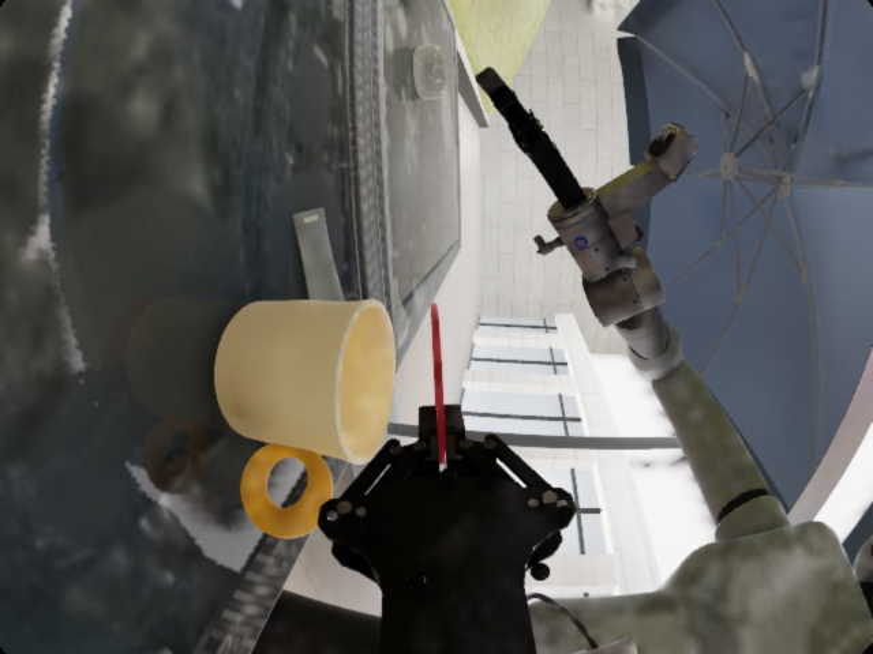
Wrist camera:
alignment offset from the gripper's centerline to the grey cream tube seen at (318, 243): Left 89 mm and up 48 mm
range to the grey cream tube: 279 mm
